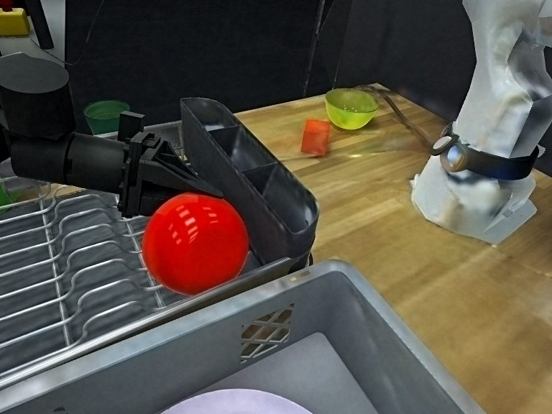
**Which is closer: the red bowl seen at (218, 246), the red-orange block seen at (320, 129)?**
The red bowl

**distance camera point (254, 266)
(Unit: cm) A rough figure will do.**
Approximately 46 centimeters

**Guess how far the yellow-green bowl seen at (347, 111) is from the lens. (Unit: cm) A rough figure will do.**
Approximately 77 centimeters

**What is the direct line distance between the yellow-green bowl seen at (347, 111) and the red-orange block seen at (320, 129) (cm)? A rough figure will do.**
Approximately 10 centimeters

**Where along the depth axis is point (238, 217), counting from the camera (cm)? A rough figure will do.**
Approximately 37 centimeters

**What distance is point (307, 403) from the camera at (cm)? A rough figure will do.**
Approximately 37 centimeters

**Please tell me the depth of point (149, 257) as seen from the camera. (Unit: cm) A rough figure will do.**
Approximately 35 centimeters

**Give me the range from the camera to point (192, 216). (Unit: cm) A rough figure will do.**
Approximately 34 centimeters

